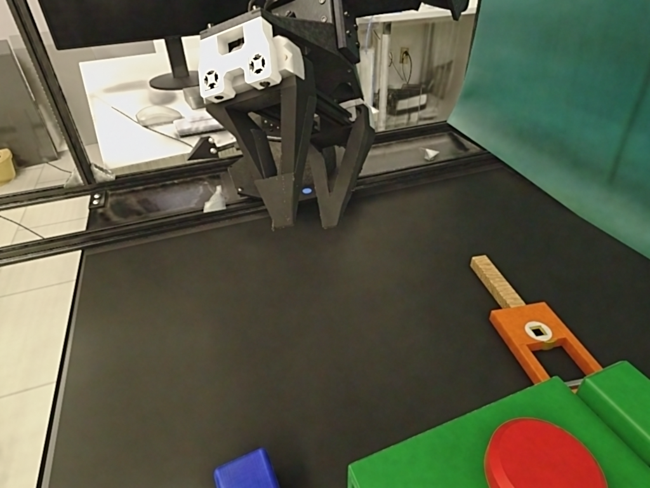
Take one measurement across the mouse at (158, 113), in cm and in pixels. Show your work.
Real size ≈ 10.1 cm
Endpoints: (135, 118), (177, 110)
Size in pixels = sqrt((177 - 135)^2 + (118 - 110)^2) = 43 px
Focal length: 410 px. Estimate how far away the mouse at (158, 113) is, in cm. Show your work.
Depth = focal length * real size / size in pixels = 410 * 10.1 / 43 = 96.3 cm
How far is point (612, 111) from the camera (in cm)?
56.3
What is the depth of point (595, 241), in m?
0.564
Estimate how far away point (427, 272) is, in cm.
52.0
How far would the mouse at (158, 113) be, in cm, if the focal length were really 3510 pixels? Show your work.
Depth = focal length * real size / size in pixels = 3510 * 10.1 / 43 = 824.4 cm
